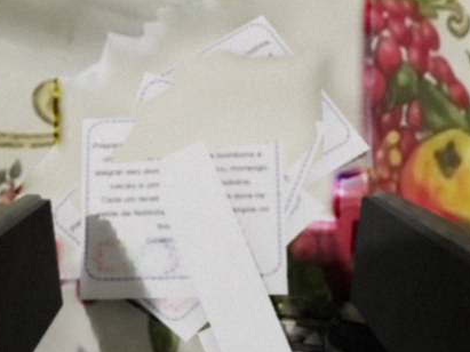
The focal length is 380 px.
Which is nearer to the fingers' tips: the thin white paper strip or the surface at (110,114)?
The thin white paper strip sits closer.
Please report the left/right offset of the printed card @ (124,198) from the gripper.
Best guess: 0.025 m left.
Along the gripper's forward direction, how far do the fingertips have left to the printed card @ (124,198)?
The printed card @ (124,198): 0.024 m.
